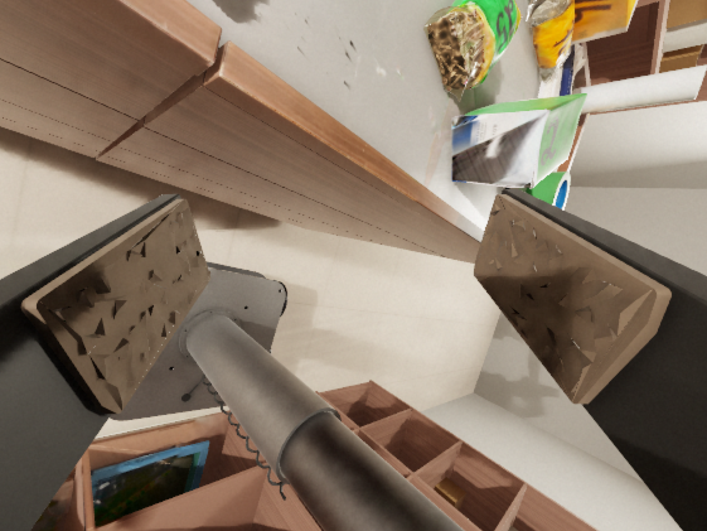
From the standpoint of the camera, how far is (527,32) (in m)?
0.446

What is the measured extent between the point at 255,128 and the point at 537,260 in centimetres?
21.9

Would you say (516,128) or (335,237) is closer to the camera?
(516,128)

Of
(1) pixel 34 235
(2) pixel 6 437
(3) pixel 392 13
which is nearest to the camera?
(2) pixel 6 437

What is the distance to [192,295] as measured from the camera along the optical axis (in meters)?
0.071

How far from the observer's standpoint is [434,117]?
13.08 inches

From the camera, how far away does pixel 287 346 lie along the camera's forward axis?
1.508 meters

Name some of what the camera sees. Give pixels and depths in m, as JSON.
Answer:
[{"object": "white roll", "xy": [686, 85], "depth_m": 0.544}, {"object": "green box", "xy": [500, 143], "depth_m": 0.328}]

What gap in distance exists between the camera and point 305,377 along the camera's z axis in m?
1.650

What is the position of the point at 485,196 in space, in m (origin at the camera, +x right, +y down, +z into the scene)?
(0.202, -0.102, 0.472)

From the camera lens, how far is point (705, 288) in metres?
0.039

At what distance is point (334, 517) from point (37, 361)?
49.2cm

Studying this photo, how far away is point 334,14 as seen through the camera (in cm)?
22.1

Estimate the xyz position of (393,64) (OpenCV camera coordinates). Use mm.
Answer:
(32, -175, 273)

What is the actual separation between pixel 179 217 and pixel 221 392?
2.351 feet

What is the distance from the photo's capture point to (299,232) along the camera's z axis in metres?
1.422

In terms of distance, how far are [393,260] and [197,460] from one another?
157.4cm
